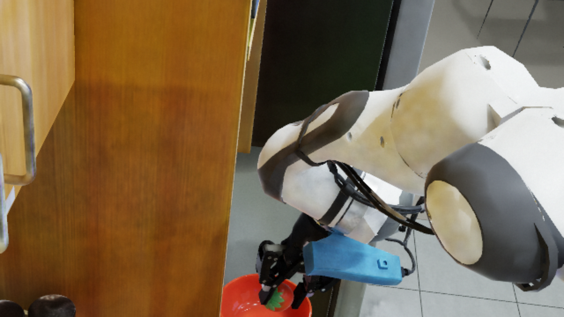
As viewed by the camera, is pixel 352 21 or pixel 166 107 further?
pixel 352 21

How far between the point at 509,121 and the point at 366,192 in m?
0.24

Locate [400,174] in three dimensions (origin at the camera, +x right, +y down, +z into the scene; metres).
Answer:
(0.109, 0.015, 0.833)

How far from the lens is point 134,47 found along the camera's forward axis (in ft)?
3.18

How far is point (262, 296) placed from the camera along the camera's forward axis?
1276 millimetres

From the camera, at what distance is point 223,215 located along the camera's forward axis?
42.92 inches

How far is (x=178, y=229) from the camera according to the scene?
1106 mm

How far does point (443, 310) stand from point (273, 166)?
71.31 inches

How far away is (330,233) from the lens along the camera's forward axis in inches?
45.92

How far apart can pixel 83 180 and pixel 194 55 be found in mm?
223

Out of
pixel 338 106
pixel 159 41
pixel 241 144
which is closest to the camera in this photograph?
pixel 338 106

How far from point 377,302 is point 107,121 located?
5.917 ft

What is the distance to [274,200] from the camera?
5.349 ft

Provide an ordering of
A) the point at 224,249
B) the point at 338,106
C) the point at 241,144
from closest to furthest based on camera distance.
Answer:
the point at 338,106 → the point at 224,249 → the point at 241,144

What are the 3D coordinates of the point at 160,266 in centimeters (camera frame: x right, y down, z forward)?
(-15.3, 13.6, 114.2)

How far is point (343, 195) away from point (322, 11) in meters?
0.67

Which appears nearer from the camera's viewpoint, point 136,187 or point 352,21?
point 136,187

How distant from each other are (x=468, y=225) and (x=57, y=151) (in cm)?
57.1

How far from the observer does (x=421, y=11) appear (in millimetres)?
1603

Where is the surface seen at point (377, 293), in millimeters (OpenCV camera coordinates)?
(288, 408, 2728)

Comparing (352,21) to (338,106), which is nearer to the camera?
(338,106)

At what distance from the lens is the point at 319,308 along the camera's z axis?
2.02 m

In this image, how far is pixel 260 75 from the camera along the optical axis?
5.553 feet
